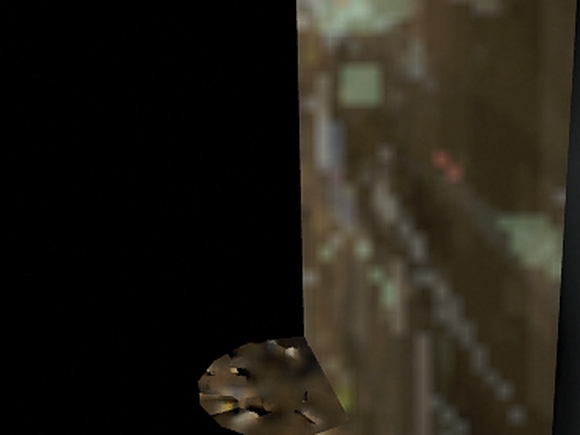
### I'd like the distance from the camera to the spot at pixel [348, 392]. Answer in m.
1.68 m

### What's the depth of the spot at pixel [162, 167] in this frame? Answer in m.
1.81 m

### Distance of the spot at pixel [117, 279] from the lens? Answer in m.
1.86 m

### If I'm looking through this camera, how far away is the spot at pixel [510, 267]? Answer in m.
1.00 m

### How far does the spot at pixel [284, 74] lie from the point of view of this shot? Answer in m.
1.81 m

